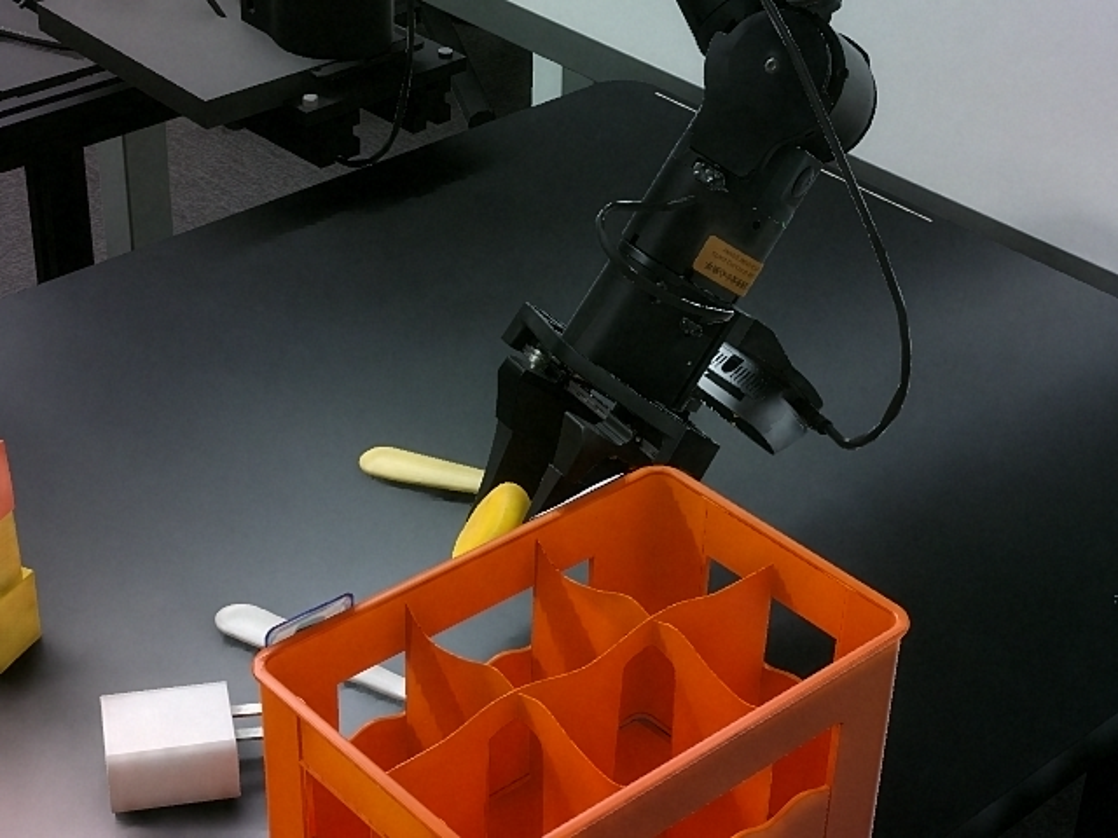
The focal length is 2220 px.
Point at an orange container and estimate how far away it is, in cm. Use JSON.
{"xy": [669, 639], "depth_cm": 77.5}
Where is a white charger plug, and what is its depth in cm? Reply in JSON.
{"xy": [147, 739], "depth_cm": 85.9}
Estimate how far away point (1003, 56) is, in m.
1.489
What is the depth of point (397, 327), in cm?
118.4
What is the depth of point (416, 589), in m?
0.784
